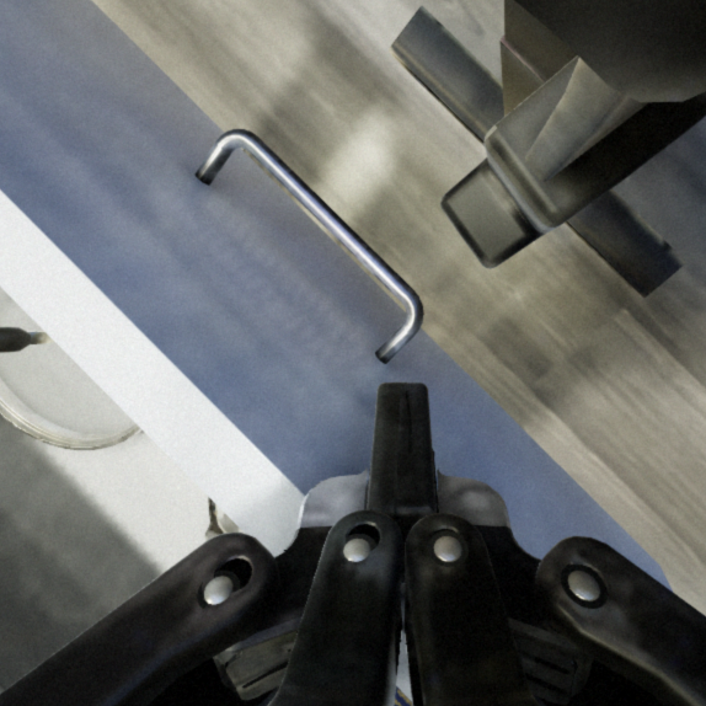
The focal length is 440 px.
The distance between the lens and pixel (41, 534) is 13.3 inches.
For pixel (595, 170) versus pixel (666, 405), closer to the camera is pixel (595, 170).
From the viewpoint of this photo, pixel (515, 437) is 8.7 inches away.
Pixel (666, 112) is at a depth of 2.5 inches.
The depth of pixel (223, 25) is 36.4 inches.
